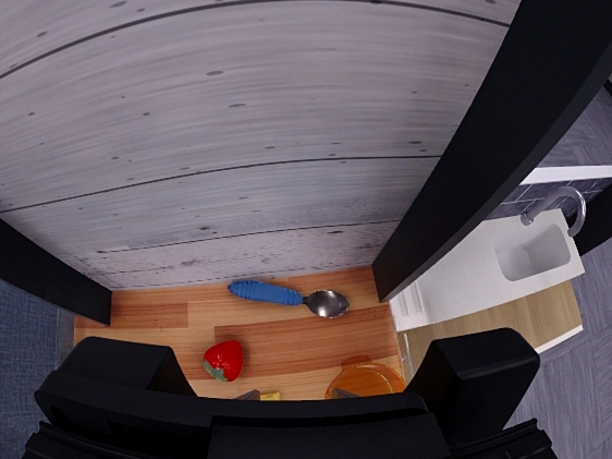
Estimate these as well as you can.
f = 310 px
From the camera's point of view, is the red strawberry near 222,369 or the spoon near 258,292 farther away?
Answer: the spoon
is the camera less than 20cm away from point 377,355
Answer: no
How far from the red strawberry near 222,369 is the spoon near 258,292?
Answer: about 9.2cm
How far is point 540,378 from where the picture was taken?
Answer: about 83.1cm
